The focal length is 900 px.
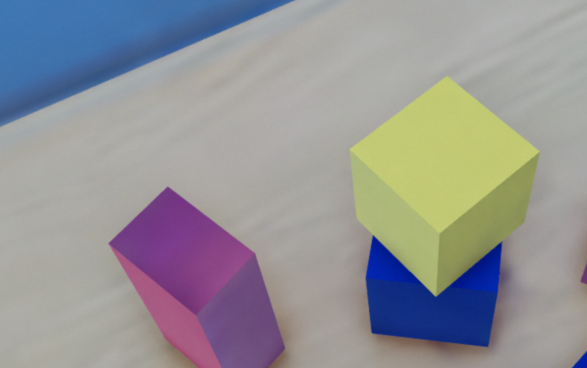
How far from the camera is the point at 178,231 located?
0.194 metres

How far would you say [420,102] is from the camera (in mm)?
195

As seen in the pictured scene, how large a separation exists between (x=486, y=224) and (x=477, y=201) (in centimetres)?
1.4

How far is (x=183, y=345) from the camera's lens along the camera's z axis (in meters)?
0.225

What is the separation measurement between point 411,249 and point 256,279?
34 millimetres

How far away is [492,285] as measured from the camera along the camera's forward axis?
0.203 meters

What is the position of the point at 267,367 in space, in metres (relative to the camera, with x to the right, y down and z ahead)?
(-0.007, 0.047, 0.233)

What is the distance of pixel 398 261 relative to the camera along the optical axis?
209 millimetres

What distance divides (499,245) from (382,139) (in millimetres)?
41

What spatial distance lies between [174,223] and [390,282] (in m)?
0.051

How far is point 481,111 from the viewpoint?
19.2cm

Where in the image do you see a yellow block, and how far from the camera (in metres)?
[443,192], 0.182 metres

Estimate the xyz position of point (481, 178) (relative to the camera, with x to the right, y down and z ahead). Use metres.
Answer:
(0.038, -0.001, 0.183)

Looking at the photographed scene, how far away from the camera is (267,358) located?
0.751 ft

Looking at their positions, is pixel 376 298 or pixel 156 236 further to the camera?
pixel 376 298

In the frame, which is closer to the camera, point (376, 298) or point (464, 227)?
point (464, 227)

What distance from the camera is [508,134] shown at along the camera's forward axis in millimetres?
188
